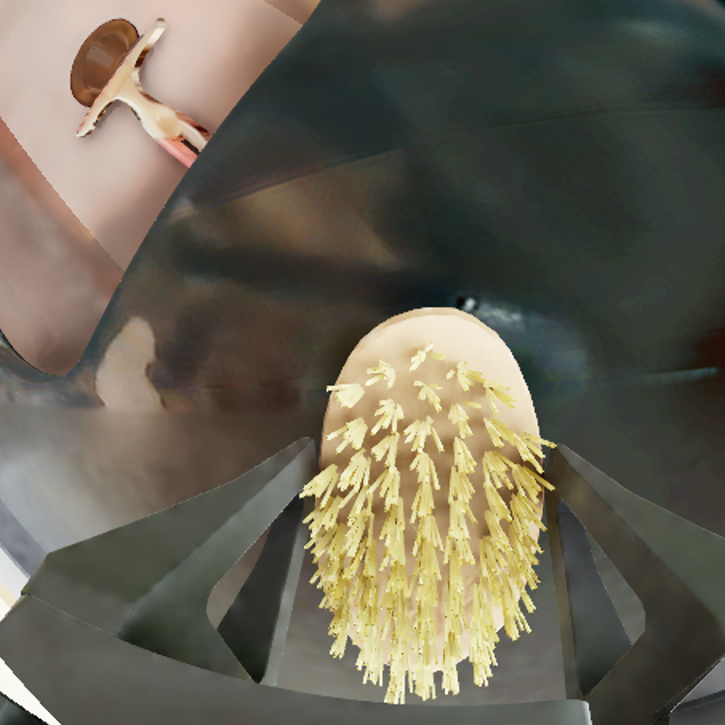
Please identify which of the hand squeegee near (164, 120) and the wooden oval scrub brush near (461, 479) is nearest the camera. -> the wooden oval scrub brush
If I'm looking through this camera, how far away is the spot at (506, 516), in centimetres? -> 9.6 centimetres
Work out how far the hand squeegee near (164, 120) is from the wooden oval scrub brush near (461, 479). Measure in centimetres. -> 30.5 centimetres
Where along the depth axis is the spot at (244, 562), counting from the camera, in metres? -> 0.193 metres
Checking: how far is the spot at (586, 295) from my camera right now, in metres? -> 0.138 metres
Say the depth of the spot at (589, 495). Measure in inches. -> 3.1 inches
